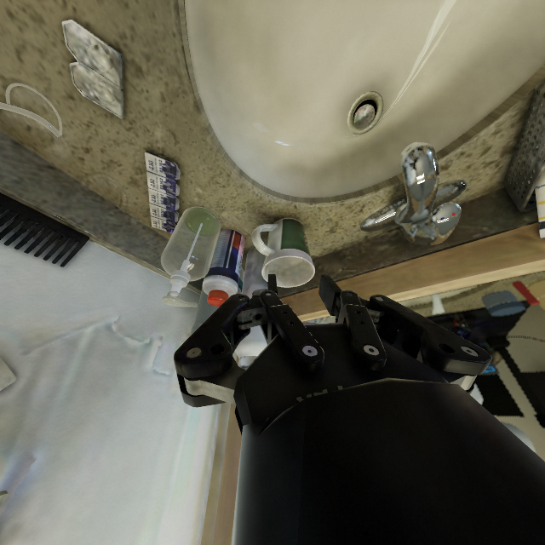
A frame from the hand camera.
### For the fingers to point straight at the black comb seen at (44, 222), how much horizontal and vertical travel is needed (cm)?
34.5 left and 4.4 up

### For the fingers to point straight at the clear handwash bottle seen at (194, 245), how much horizontal and vertical travel is needed (cm)?
13.9 left and 0.9 up

### For the fingers to point straight at the tray seen at (531, 123), how much horizontal and vertical travel is needed (cm)?
28.7 right and 15.9 up

### For the fingers to point straight at the faucet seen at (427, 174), how much horizontal and vertical travel is needed (cm)?
15.6 right and 10.1 up

### For the fingers to point straight at the point at (232, 215), how much horizontal and vertical travel is needed (cm)?
9.2 left and 4.6 up

### For the fingers to point straight at the blister strip seen at (163, 210), how much horizontal and vertical travel is needed (cm)?
21.3 left and 5.6 up

### Do you know how far the fingertips are from the mug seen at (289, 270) (cm)? Digits only.
18.9

